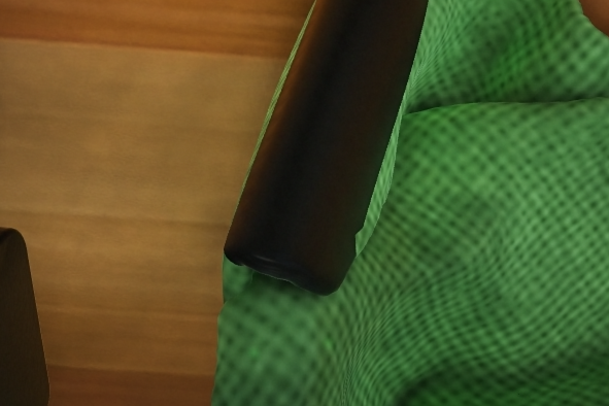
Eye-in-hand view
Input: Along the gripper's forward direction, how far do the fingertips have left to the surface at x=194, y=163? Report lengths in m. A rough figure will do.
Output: 0.05 m
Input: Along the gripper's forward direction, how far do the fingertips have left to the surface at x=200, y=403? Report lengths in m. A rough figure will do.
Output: 0.05 m
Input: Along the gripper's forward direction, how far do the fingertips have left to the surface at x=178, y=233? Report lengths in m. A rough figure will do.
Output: 0.05 m
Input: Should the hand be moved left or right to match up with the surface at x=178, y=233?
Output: left
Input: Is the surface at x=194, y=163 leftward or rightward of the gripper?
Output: left
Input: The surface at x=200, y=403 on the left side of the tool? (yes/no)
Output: yes
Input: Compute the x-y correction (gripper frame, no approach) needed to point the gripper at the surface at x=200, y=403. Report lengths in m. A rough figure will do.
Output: left by 0.03 m and down by 0.05 m
